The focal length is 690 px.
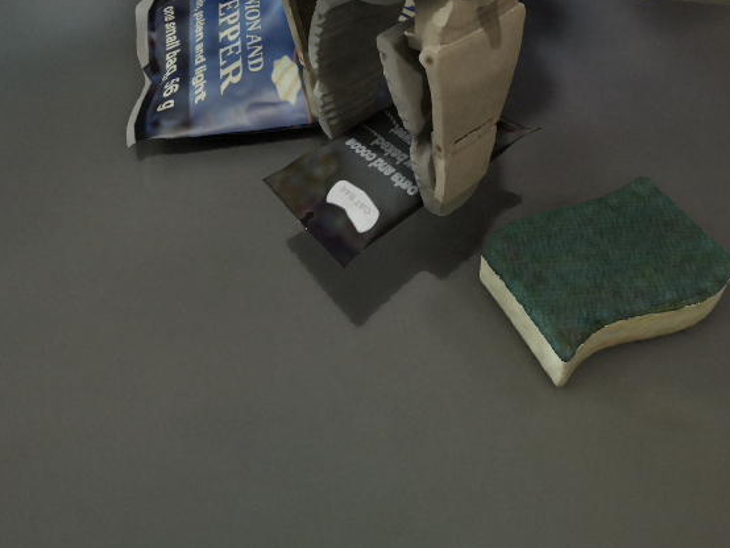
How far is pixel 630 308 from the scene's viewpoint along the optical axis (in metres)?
0.321

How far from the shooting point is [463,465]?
0.312m

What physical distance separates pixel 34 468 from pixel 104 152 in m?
0.191

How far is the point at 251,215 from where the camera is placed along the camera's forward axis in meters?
0.389

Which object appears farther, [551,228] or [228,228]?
[228,228]

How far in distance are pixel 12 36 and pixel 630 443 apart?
468 millimetres

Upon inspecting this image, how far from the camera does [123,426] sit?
0.324 meters

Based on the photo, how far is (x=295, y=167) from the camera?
1.037 ft

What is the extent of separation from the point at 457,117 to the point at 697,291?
0.522 feet

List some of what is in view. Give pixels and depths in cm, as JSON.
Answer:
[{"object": "snack bar", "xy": [365, 166], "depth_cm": 31.0}]

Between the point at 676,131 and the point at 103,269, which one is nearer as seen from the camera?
the point at 103,269

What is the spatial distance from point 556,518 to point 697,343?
118 millimetres

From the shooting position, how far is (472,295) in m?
0.359

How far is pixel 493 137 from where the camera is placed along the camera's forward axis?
28.1 cm

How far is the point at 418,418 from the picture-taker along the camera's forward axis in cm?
32.4

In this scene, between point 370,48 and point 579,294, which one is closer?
point 370,48

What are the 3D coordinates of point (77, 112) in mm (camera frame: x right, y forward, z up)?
(-182, 435, 102)

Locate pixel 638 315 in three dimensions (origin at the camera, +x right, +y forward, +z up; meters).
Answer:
(0.129, 0.324, -0.019)
